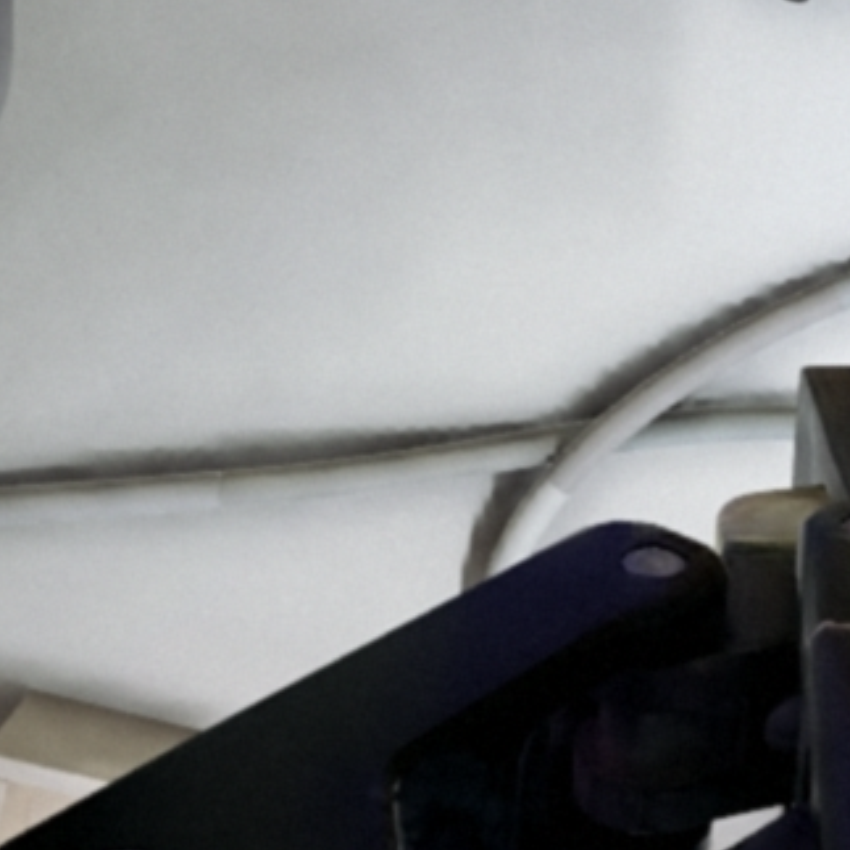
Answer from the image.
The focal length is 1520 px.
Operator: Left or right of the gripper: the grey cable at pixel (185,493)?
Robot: left
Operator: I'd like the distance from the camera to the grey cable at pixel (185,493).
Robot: about 32.1 centimetres
